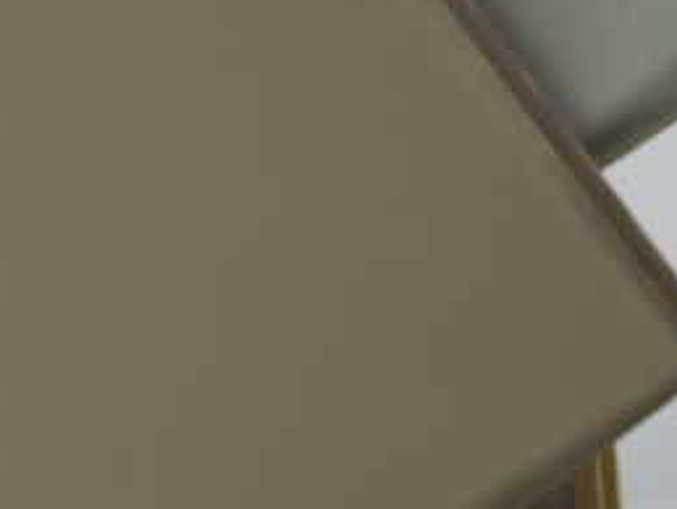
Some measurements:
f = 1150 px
[request] is the spot at pixel (497,497) closer than 30 cm to the camera
Answer yes or no.
[reply] yes
[request] Tell me how far into the scene the spot at pixel (492,324) sits, measured from the camera. Tell me briefly.
[reply] Roughly 24.4 cm.
[request] What's the depth of the spot at pixel (242,452) in this frame? Tell me briefly.
[reply] 23.9 cm or so.
[request] Give me the depth of the spot at pixel (565,108). Tell me briefly.
[reply] 28.9 cm.
